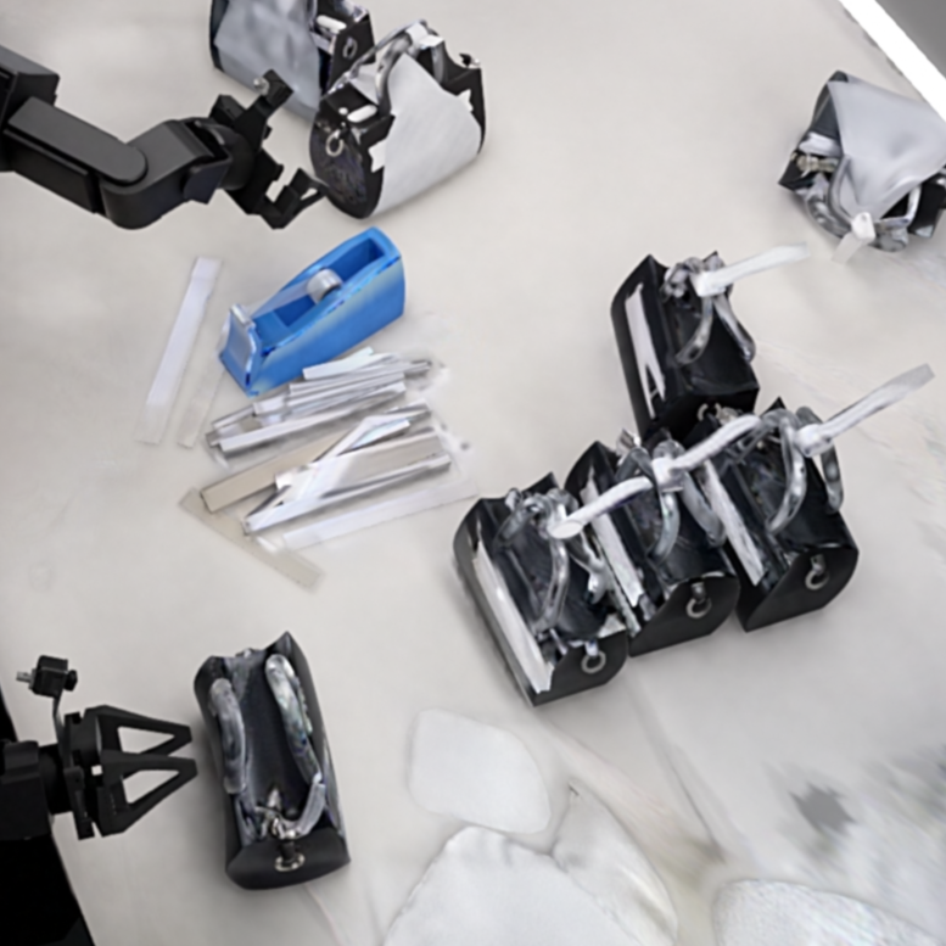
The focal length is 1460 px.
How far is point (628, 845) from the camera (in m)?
1.368
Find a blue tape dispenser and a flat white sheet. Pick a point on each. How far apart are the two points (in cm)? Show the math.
Blue tape dispenser: pixel (270, 345), depth ~ 160.4 cm
Flat white sheet: pixel (502, 795), depth ~ 139.9 cm
Gap in the image plane ~ 50.1 cm
Depth gap = 160.4 - 139.9 = 20.5 cm
Straight-line distance = sqrt(gap in the image plane**2 + depth gap**2) = sqrt(50.1**2 + 20.5**2) = 54.1 cm
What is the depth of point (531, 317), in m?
1.694
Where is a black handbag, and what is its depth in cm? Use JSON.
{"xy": [673, 360], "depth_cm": 148.5}
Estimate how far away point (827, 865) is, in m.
1.372
